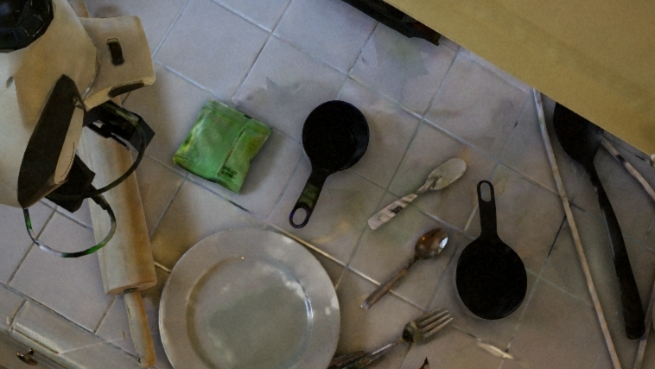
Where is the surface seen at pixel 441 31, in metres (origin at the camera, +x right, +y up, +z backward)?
(0.090, 0.121, -0.817)

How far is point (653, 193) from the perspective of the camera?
1.374 metres

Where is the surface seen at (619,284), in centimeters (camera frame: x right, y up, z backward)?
(36.7, -12.6, -130.3)

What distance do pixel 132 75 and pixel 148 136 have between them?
0.445ft

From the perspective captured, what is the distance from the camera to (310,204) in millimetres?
1233

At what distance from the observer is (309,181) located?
123.8cm

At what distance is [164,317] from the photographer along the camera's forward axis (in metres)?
1.172

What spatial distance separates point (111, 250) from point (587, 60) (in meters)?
0.601

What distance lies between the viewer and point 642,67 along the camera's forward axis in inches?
28.95

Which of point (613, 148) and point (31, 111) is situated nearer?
point (31, 111)

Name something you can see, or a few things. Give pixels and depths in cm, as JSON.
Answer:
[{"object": "white plate", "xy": [258, 311], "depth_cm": 121.4}, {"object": "spoon", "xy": [452, 170], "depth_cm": 132.3}, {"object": "green packet", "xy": [232, 143], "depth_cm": 124.6}, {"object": "black ladle", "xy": [582, 140], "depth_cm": 137.4}]

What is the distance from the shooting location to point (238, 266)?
1.222m

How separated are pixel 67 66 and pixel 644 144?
18.20 inches

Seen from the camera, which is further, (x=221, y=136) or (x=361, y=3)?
(x=361, y=3)

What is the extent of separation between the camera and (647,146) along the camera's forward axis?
822 mm

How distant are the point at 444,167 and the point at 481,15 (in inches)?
21.98

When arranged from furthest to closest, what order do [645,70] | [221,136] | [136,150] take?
[221,136]
[136,150]
[645,70]

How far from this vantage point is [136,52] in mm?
920
